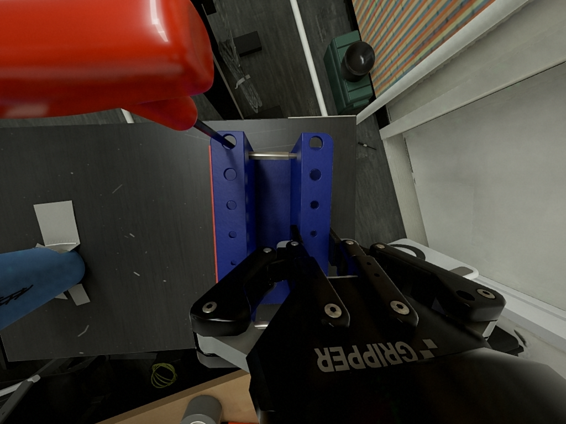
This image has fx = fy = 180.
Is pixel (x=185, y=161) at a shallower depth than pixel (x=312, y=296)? no
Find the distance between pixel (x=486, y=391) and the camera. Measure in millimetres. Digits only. 27
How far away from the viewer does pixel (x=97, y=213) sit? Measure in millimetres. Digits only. 225
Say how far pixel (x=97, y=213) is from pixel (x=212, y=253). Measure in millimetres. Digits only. 153
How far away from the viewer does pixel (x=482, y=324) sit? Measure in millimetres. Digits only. 72
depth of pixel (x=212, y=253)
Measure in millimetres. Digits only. 238
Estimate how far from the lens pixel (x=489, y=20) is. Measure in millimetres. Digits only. 320
